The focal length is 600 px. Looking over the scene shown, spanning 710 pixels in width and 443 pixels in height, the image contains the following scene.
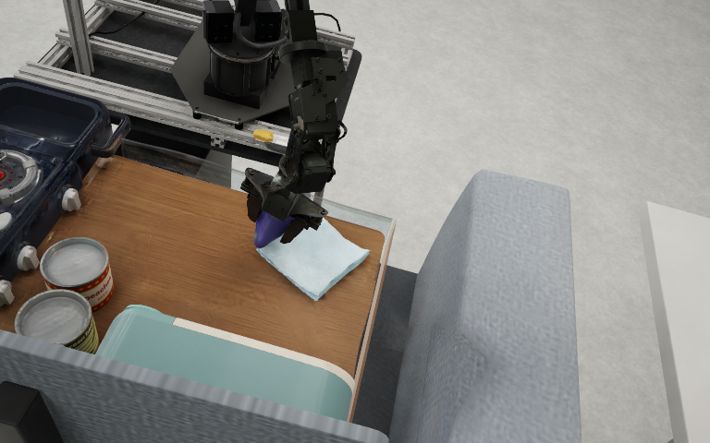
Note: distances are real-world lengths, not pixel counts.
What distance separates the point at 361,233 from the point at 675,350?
41.3 centimetres

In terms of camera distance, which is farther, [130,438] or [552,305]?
[552,305]

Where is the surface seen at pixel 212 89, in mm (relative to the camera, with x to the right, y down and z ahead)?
(-213, -198, 901)

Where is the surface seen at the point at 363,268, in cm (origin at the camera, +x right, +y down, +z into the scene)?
(1.1, 6.0, 77.0)

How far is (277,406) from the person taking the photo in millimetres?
308

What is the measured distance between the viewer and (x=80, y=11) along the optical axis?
2.970 ft

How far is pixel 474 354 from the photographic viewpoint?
24.92 inches

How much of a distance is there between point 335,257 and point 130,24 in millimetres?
644

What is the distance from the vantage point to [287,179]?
0.618m

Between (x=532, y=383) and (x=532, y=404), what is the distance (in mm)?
22

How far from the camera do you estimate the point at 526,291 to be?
663mm

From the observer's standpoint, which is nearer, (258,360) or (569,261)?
(258,360)

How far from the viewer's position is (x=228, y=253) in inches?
29.45

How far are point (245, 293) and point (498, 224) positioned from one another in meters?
0.321

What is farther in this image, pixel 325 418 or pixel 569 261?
pixel 569 261

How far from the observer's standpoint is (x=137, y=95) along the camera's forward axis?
91.0 cm

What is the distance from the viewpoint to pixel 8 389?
1.085ft

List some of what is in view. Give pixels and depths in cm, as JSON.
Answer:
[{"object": "stove knob", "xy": [27, 259], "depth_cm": 66.6}]
